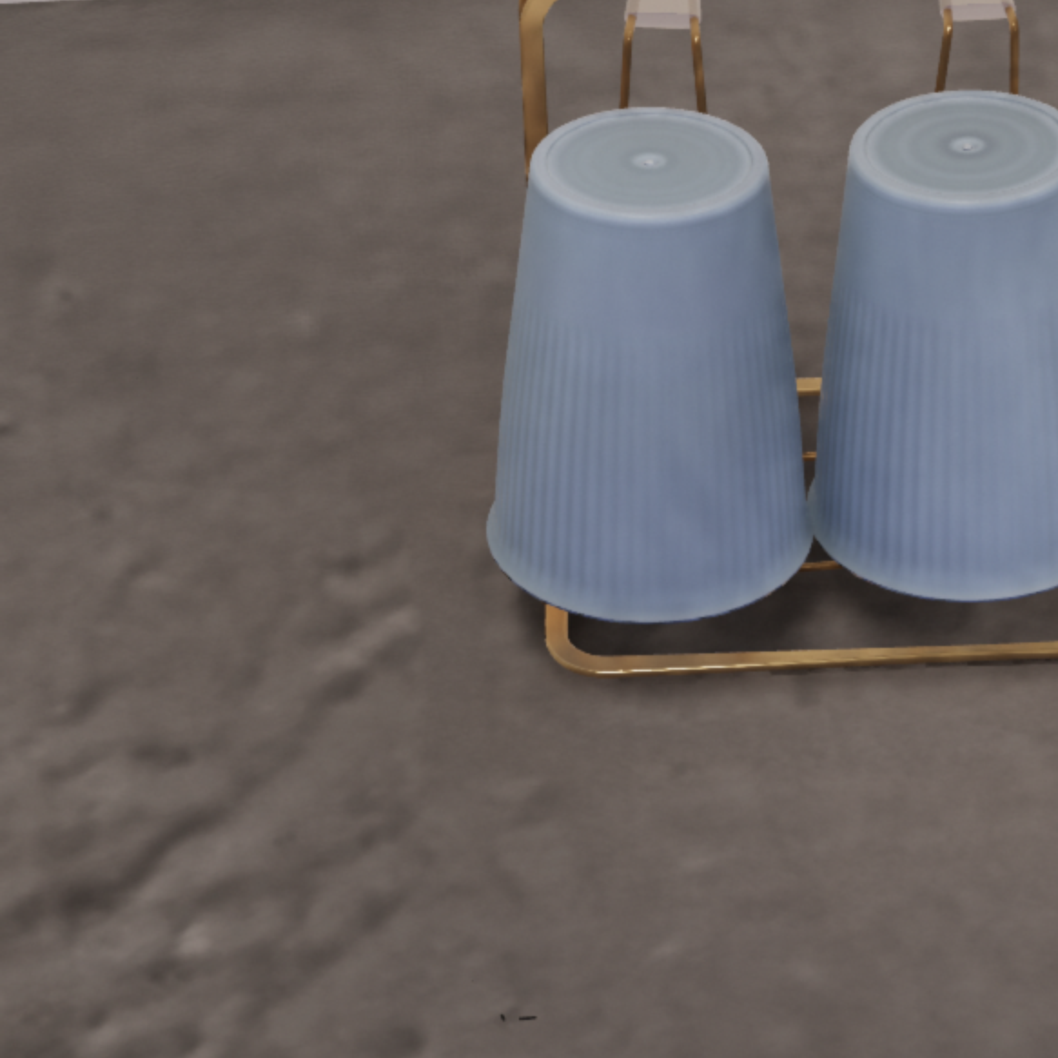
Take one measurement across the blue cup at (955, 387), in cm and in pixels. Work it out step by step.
Physical size ~ 12.7 cm
Edge pixels: (919, 96), (982, 602)
Size in pixels = sqrt((982 - 919)**2 + (602 - 96)**2) = 510 px
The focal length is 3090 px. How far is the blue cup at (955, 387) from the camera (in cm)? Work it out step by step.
Depth = focal length * physical size / size in pixels = 3090 * 12.7 / 510 = 76.9 cm
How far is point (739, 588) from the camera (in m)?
0.772
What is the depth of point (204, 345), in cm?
94.6
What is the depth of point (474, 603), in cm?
84.4
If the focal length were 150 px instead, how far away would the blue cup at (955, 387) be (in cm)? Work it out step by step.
Depth = focal length * physical size / size in pixels = 150 * 12.7 / 510 = 3.7 cm
